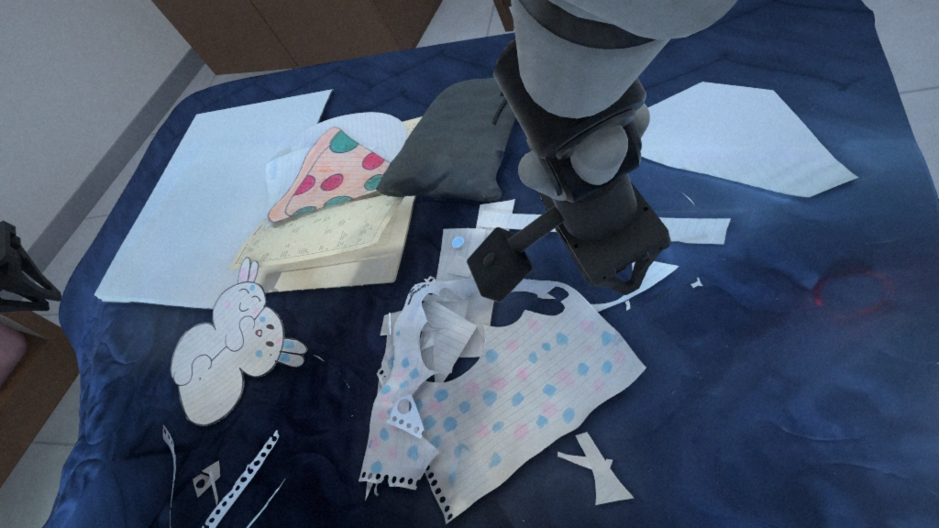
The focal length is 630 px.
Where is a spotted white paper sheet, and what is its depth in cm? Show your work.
Pixel: (578, 347)
Opposite edges: (363, 463), (576, 290)
Size in the image = sqrt((576 - 363)**2 + (463 - 290)**2) = 274 px
Physical size ~ 25.4 cm
Distance from the camera = focal length * physical size / size in the image = 630 * 25.4 / 274 = 58.4 cm
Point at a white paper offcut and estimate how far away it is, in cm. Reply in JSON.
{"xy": [759, 135], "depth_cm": 62.3}
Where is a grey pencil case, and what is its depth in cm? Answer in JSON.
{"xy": [426, 159], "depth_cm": 71.1}
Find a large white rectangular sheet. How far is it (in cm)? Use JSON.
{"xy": [190, 230], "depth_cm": 85.5}
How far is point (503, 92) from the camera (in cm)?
33.2
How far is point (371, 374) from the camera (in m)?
0.640
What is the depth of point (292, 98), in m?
0.981
